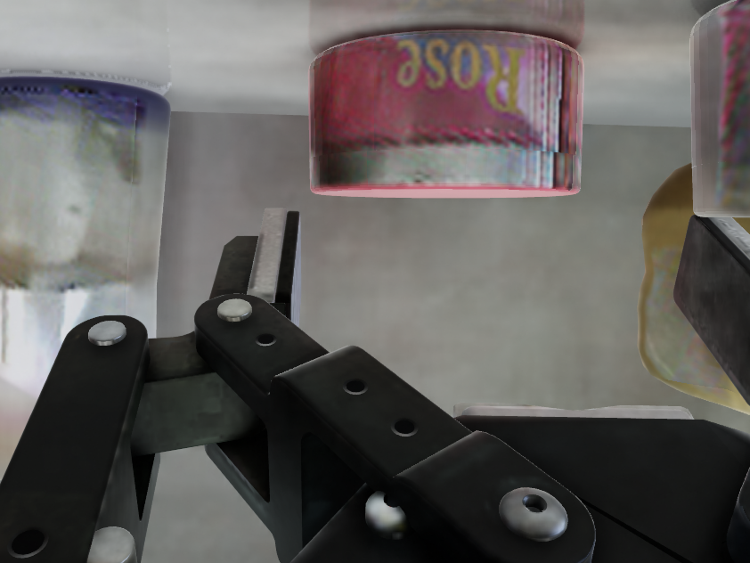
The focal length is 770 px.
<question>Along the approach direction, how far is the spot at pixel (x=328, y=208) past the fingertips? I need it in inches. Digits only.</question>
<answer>4.6</answer>
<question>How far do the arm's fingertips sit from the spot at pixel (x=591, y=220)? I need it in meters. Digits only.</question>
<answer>0.165</answer>
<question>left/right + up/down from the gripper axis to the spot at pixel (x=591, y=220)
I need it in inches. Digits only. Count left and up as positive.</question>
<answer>[-2.8, -2.4]</answer>
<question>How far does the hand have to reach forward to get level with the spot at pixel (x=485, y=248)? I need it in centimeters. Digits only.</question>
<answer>12.2</answer>
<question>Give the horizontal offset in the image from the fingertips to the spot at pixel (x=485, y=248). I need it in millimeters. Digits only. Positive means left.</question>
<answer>-27</answer>
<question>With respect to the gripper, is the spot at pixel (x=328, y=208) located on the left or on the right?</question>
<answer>left</answer>
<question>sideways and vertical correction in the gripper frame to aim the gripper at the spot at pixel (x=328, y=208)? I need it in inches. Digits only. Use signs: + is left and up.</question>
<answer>[1.5, -1.9]</answer>
